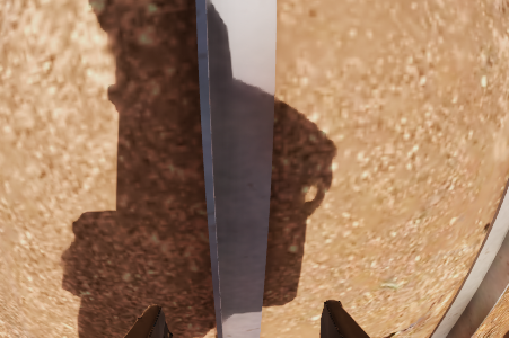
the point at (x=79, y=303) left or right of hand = left
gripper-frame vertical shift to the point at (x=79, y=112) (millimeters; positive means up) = 58
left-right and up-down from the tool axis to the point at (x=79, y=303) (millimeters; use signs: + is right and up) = (-89, -48)
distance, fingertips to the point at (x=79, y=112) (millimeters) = 91
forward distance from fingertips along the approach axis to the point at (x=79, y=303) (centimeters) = 4
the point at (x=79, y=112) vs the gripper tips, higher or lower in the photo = higher
